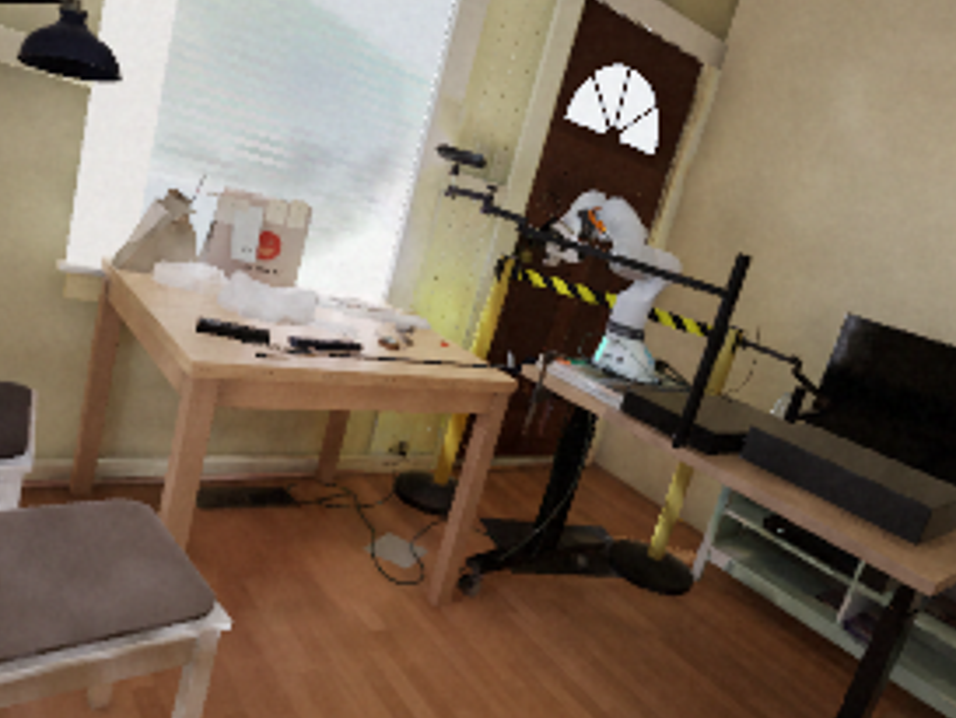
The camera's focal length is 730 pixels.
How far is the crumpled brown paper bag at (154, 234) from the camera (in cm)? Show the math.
Actual size ≈ 18.5 cm
Edges: (154, 196), (154, 262)
Size in the image = 262 − 196 = 66 px
Depth = focal length × actual size ÷ size in the image = 730 × 18.5 ÷ 66 = 204.6 cm
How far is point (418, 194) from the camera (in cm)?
271.5
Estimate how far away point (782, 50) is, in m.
3.266
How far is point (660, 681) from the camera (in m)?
2.202
